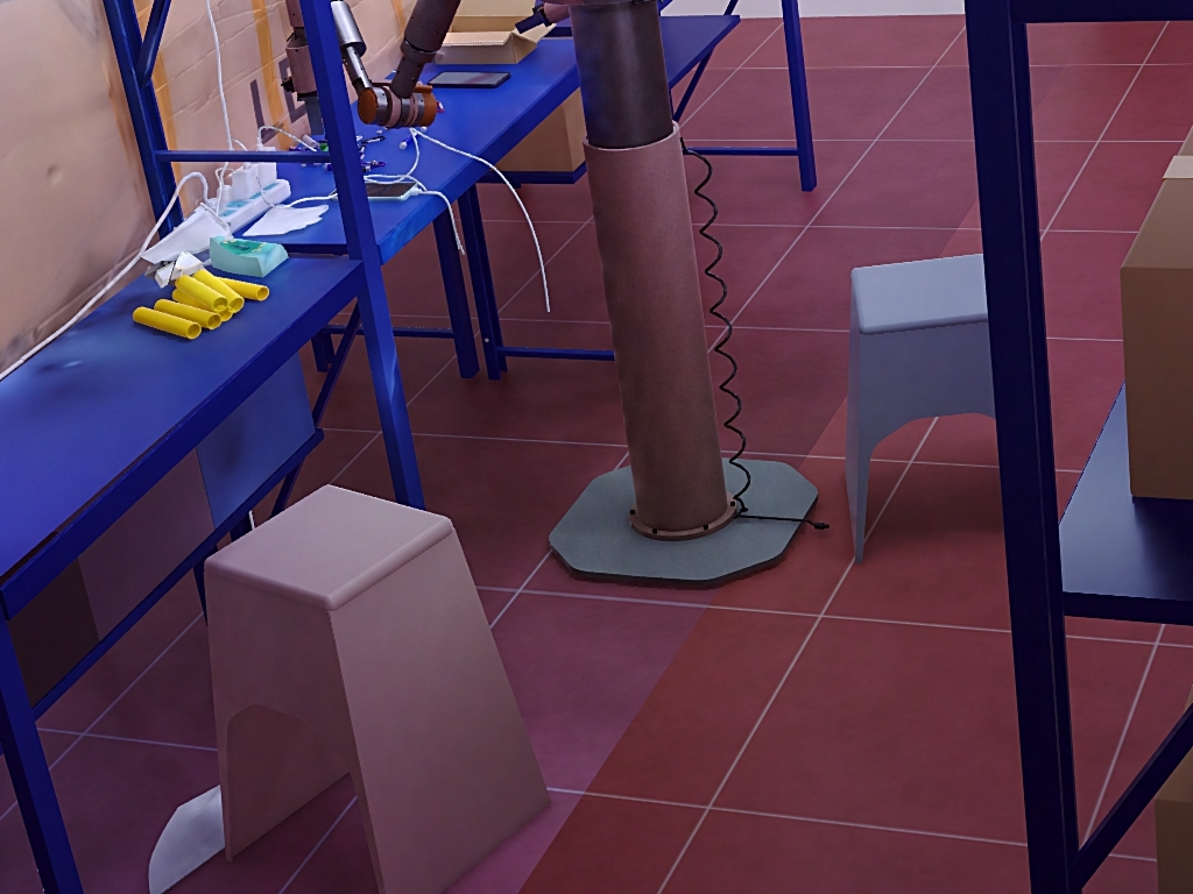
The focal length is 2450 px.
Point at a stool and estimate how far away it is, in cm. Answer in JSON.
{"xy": [948, 371], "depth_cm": 443.2}
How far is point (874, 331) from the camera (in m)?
4.411
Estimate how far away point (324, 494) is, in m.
3.894
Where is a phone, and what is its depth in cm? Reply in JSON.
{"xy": [458, 83], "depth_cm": 486.4}
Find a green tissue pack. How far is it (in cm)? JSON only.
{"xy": [223, 254], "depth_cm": 412.1}
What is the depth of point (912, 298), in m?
4.484
